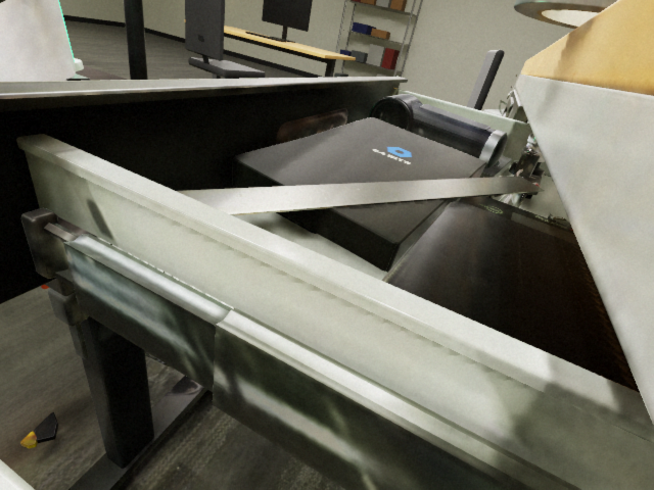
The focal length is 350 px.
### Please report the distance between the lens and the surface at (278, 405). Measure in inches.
3.8 inches

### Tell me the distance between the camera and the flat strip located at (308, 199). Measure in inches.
8.0 inches

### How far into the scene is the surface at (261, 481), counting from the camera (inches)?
32.2 inches

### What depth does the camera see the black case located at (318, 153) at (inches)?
10.5 inches

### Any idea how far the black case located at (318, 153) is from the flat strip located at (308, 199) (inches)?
3.0 inches

